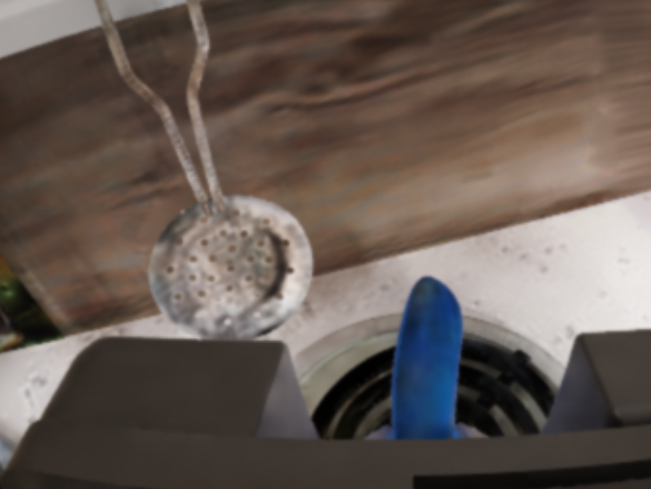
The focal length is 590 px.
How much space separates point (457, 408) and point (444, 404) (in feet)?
0.139

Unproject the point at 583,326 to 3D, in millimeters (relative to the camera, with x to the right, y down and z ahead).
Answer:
(105, 34, 224)

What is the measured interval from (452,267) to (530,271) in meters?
0.035

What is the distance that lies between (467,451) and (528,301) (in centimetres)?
21.6

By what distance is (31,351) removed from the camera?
255 millimetres

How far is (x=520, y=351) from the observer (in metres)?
0.204

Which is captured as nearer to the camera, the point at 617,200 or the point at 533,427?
the point at 533,427

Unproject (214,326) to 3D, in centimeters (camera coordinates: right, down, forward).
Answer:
(-3.3, 2.4, 17.4)

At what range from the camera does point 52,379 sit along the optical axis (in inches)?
9.55

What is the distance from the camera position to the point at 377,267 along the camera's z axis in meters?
0.262

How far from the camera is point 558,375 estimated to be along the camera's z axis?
198mm

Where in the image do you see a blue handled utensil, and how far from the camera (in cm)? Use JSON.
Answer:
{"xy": [442, 333], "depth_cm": 15.9}

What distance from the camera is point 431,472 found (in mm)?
34

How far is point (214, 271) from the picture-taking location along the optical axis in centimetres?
16.7

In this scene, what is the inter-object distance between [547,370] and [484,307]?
0.045 metres

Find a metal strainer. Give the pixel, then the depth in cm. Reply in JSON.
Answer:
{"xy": [236, 328], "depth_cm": 17.6}

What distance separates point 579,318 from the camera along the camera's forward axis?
0.744 ft

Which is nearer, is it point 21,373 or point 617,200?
point 21,373

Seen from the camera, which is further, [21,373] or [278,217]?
[21,373]
